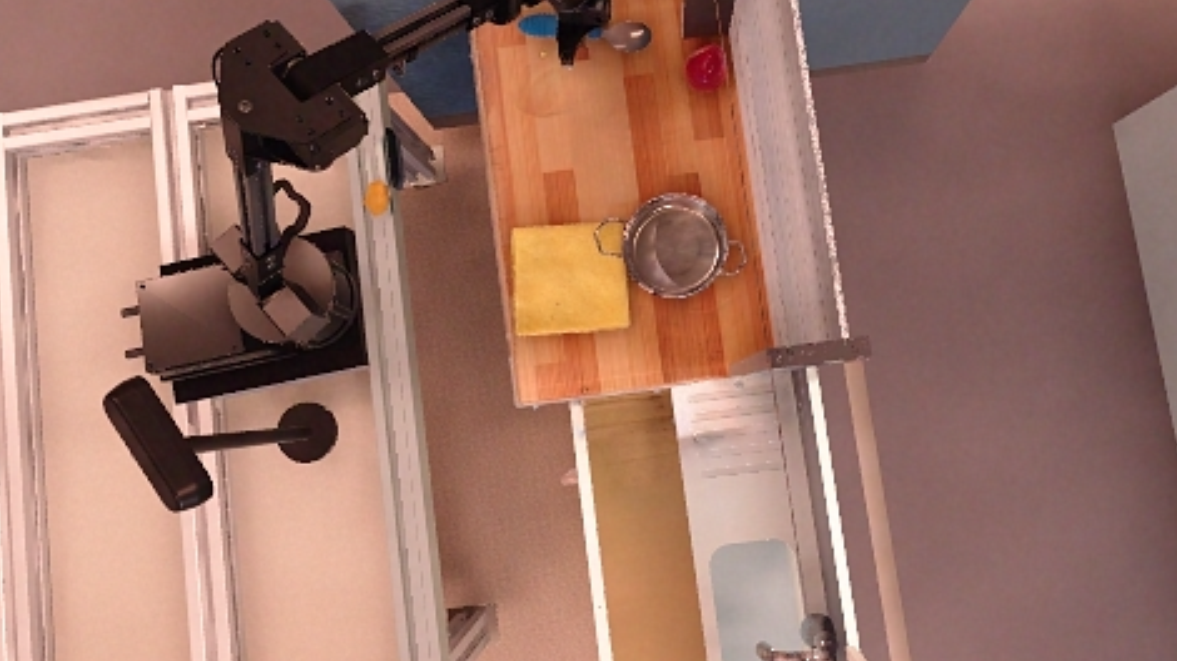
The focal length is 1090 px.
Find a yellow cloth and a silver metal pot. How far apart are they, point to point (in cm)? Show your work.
Yellow cloth: pixel (544, 301), depth ≈ 103.8 cm
Silver metal pot: pixel (664, 234), depth ≈ 104.5 cm
Gap in the image plane ≈ 13.1 cm
Depth gap = 104.5 − 103.8 = 0.7 cm
Straight-line distance = √(gap in the image plane² + depth gap²) = √(13.1² + 0.7²) = 13.1 cm
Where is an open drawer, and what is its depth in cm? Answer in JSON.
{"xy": [587, 509], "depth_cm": 109.1}
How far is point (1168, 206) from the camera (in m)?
1.370
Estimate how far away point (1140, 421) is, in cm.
148.1
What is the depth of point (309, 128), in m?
0.705
